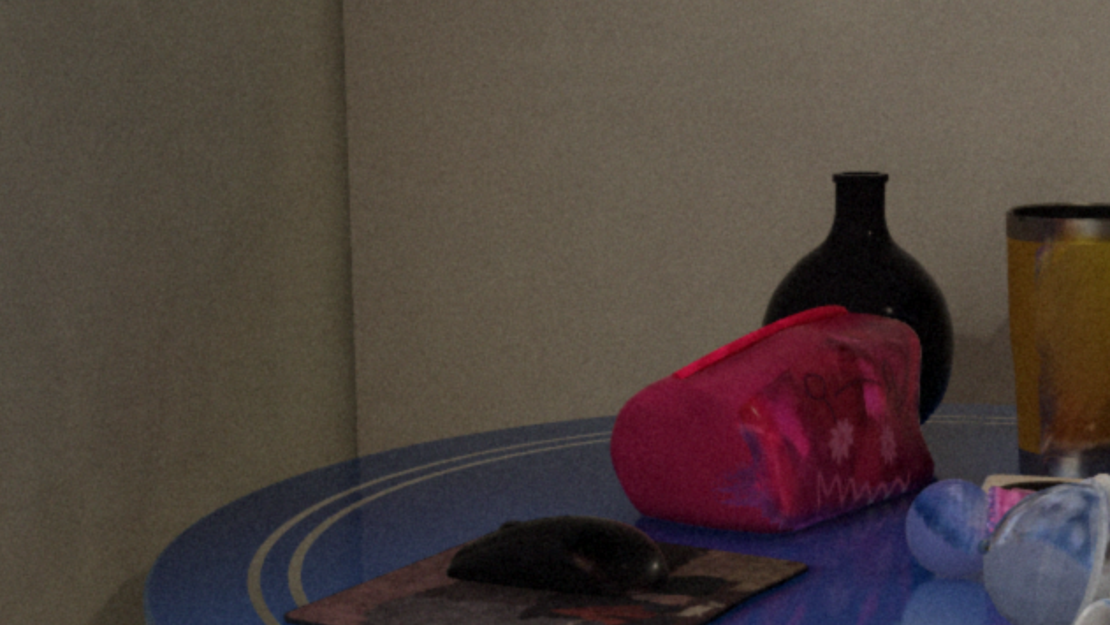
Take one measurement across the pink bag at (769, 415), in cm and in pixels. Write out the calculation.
True size ≈ 11.5 cm
Edge pixels: (742, 336), (808, 526)
Size in pixels = sqrt((808 - 742)^2 + (526 - 336)^2) = 201 px
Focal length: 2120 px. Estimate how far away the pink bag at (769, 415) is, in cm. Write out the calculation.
Distance = focal length * true size / size in pixels = 2120 * 11.5 / 201 = 121.3 cm
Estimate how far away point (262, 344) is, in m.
1.556
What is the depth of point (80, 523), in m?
1.148
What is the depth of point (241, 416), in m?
1.498
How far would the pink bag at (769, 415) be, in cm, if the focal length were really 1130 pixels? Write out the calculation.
Distance = focal length * true size / size in pixels = 1130 * 11.5 / 201 = 64.7 cm
